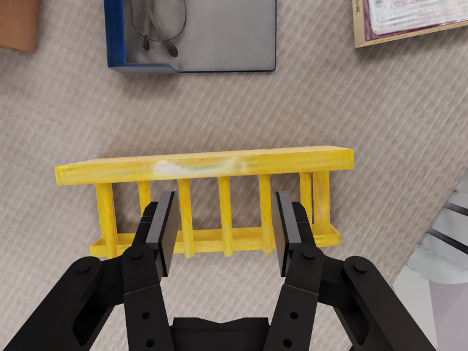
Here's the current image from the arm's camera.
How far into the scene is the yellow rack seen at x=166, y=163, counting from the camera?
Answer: 9.0 inches
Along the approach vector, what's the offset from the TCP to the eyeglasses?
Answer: 6.5 inches
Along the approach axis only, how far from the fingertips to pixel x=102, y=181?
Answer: 2.5 inches
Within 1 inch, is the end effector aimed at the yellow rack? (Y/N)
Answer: N
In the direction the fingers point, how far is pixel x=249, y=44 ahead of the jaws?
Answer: 6.8 inches
